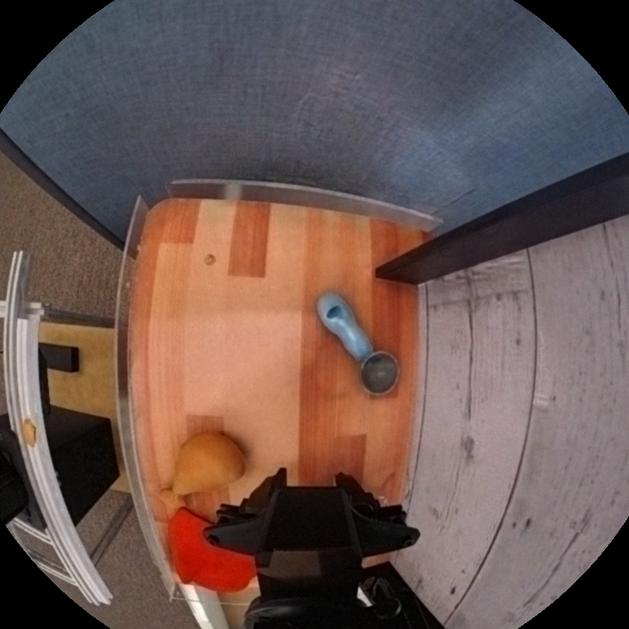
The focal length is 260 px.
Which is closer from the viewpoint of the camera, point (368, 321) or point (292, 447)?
point (292, 447)

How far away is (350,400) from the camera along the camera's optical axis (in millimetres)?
203

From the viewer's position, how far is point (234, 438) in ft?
0.58

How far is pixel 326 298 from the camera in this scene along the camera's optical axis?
191mm

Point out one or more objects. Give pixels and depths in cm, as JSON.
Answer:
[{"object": "chicken leg", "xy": [222, 465], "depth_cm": 14.5}]

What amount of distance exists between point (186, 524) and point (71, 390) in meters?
0.55

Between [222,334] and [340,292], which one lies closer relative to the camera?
[222,334]

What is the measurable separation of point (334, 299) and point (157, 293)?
0.14m

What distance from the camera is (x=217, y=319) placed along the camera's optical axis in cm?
18.4

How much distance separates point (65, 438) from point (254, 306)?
1.558 ft

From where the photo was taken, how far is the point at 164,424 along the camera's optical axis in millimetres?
166

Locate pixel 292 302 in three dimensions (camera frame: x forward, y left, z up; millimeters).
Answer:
(199, 17, 10)

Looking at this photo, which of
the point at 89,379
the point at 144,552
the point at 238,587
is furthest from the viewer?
the point at 144,552

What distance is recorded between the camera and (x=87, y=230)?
1.941 ft

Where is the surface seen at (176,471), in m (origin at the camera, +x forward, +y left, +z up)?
(0.145, 0.102, -0.116)

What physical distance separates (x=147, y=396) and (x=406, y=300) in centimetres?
23.5

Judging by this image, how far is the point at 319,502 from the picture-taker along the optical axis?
0.238 feet

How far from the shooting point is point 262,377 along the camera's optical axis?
188mm
